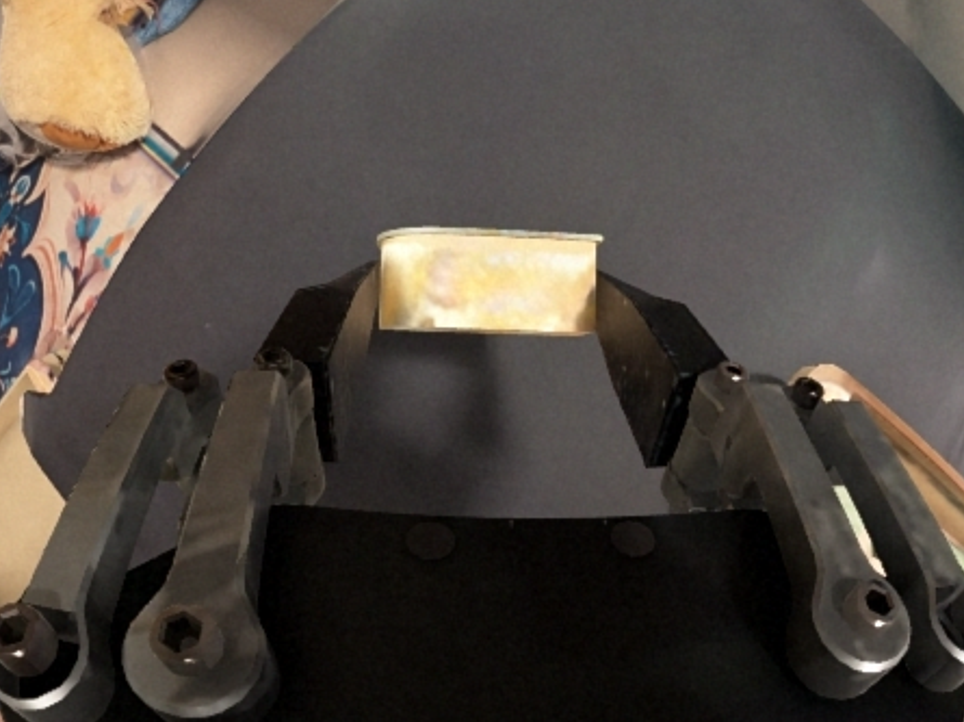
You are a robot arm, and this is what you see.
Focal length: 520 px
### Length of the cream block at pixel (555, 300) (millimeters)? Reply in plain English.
52 mm or so.

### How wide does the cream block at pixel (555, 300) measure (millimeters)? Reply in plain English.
My estimate is 25 mm.

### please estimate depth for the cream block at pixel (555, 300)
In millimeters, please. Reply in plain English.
That's 123 mm.

